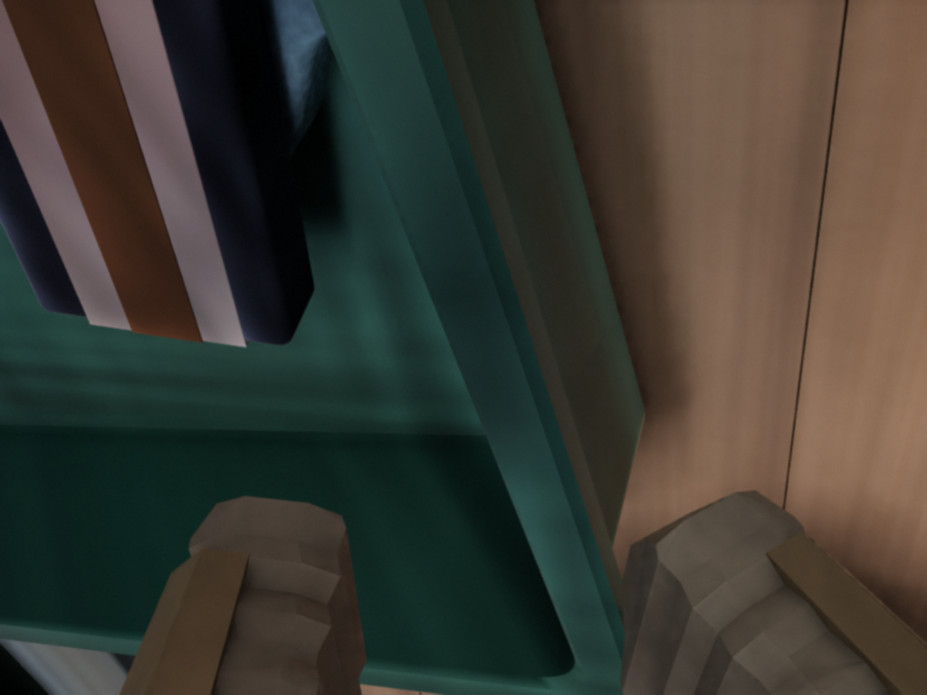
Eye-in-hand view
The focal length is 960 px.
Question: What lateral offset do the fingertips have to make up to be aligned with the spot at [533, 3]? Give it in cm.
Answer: Right: 1.2 cm.

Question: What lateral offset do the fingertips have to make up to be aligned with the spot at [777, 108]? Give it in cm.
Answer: Right: 6.1 cm.

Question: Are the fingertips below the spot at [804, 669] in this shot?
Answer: No.

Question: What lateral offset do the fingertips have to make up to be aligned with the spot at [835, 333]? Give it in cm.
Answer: Right: 8.8 cm.

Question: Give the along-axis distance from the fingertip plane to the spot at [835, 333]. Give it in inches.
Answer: Roughly 3.7 in.

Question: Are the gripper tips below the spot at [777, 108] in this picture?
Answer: Yes.

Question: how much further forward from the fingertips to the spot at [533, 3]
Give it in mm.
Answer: Roughly 108 mm.

